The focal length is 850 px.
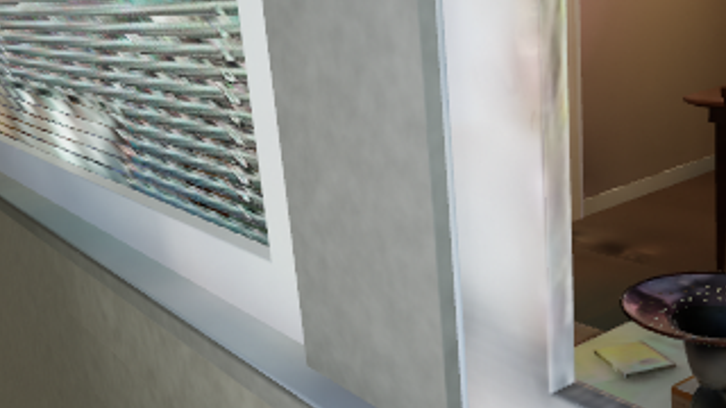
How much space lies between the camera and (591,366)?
0.718m

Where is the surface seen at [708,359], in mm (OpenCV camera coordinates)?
(183, 80, 441)

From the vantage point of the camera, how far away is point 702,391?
1.502 feet

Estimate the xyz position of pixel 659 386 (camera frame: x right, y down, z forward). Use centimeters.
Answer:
(24.3, 14.5, 67.7)

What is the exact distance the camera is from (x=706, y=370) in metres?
0.445

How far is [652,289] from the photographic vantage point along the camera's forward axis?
48.1 centimetres

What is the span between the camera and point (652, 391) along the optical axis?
2.202 ft

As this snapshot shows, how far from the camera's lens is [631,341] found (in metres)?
0.755

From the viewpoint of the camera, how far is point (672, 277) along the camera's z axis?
1.604ft

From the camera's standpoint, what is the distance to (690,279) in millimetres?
487

